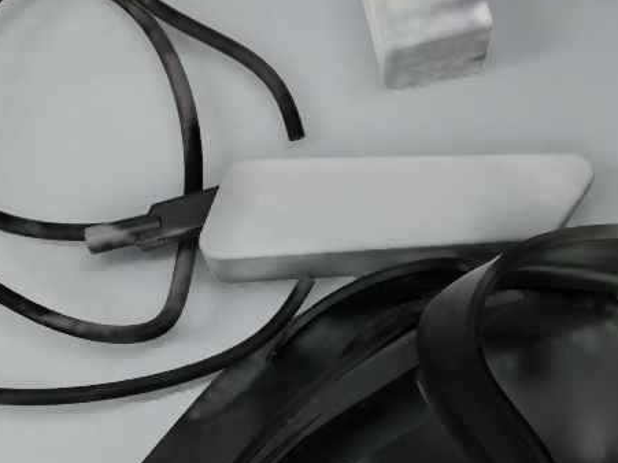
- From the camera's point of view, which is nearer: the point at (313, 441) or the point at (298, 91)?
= point at (313, 441)
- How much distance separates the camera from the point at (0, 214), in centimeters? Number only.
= 33
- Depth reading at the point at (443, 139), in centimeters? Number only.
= 34
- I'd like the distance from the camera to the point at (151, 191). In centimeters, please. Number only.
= 34
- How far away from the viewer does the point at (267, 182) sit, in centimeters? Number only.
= 31
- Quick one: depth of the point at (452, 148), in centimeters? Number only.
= 34
